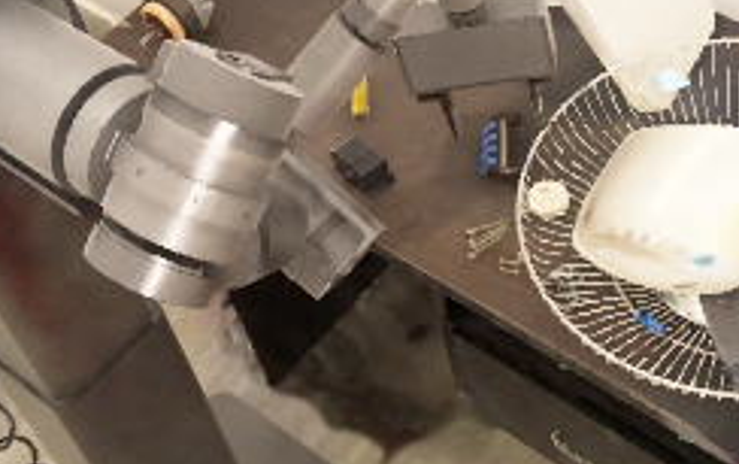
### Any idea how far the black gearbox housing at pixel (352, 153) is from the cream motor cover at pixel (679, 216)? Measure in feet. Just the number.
1.2

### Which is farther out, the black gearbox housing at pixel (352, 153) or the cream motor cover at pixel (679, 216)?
black gearbox housing

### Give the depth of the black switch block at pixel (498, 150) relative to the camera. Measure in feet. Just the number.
4.9

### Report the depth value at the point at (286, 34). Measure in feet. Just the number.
5.5

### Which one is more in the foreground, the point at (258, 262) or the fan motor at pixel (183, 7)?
point at (258, 262)

